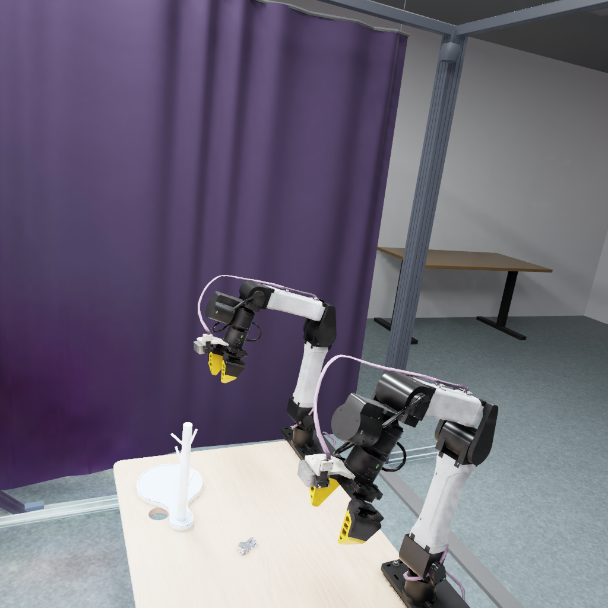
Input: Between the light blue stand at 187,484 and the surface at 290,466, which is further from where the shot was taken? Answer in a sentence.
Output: Between the surface at 290,466 and the light blue stand at 187,484, the greater distance from the camera belongs to the surface at 290,466.
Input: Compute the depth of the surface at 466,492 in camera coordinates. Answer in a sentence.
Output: The surface at 466,492 is at a depth of 2.62 m.
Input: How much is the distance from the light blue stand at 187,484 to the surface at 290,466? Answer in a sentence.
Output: The distance separating the light blue stand at 187,484 and the surface at 290,466 is roughly 0.40 m.
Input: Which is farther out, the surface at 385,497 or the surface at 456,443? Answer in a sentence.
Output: As for the surface at 385,497 and the surface at 456,443, the farther away is the surface at 385,497.
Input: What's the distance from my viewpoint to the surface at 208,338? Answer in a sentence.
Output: The distance from the camera to the surface at 208,338 is 1.37 m.
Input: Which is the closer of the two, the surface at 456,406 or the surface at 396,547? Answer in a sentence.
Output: For the surface at 456,406 versus the surface at 396,547, closer to the camera is the surface at 456,406.
